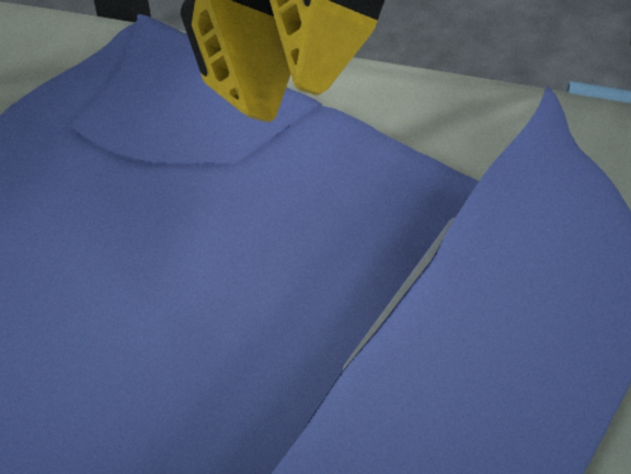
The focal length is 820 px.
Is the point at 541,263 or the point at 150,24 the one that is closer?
the point at 541,263

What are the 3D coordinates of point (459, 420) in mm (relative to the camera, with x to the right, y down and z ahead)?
(70, 90, 401)

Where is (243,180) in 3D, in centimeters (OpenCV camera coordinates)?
(-5.1, -4.0, 58.8)

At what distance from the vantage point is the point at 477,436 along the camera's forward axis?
40.6cm

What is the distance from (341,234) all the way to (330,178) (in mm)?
54

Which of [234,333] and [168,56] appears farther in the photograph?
[168,56]

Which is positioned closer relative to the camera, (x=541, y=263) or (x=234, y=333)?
(x=541, y=263)

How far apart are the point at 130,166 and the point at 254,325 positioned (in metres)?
0.17

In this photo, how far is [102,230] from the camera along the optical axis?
553mm

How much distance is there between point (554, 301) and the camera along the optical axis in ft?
1.50

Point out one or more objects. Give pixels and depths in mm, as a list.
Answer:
- light blue sheet clip (627,98): 666 mm

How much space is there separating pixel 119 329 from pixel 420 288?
0.20m

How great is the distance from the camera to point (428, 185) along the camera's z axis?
23.12 inches

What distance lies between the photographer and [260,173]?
592mm

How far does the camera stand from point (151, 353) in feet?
1.61

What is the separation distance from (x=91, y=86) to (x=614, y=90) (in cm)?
42.2

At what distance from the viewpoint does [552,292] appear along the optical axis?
1.504 ft

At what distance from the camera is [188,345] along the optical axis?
0.50 meters
